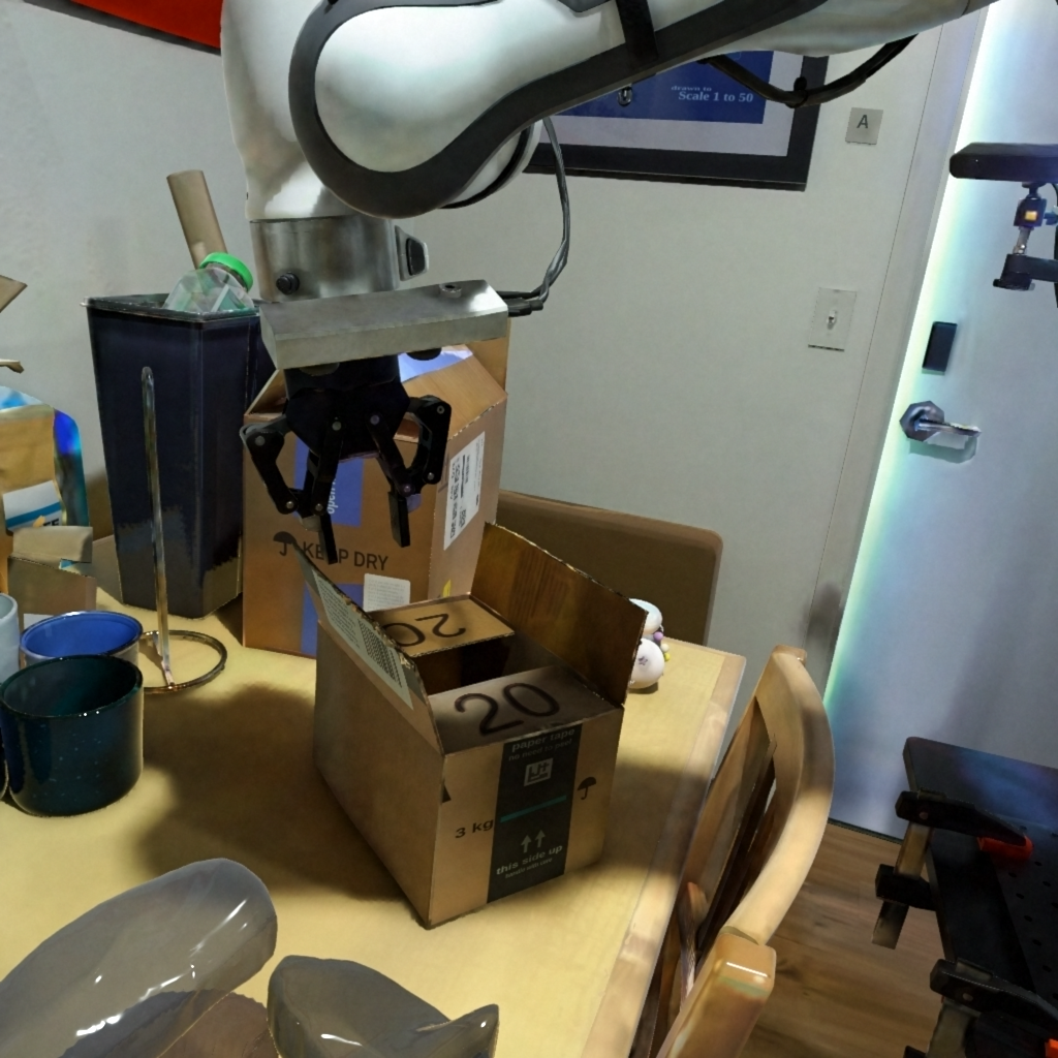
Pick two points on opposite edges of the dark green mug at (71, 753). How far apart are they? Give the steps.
True span: about 13.3 cm
Endpoints: (71, 655), (71, 815)
Span in the image = 815 - 655 = 160 px
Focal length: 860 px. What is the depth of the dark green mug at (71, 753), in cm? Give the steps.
Distance from the camera = focal length * true span / span in the image = 860 * 13.3 / 160 = 71.5 cm
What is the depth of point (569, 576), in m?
0.704
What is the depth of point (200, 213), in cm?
103.1
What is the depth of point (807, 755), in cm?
67.4
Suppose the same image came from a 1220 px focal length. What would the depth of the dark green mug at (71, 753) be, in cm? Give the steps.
Distance from the camera = focal length * true span / span in the image = 1220 * 13.3 / 160 = 101.4 cm
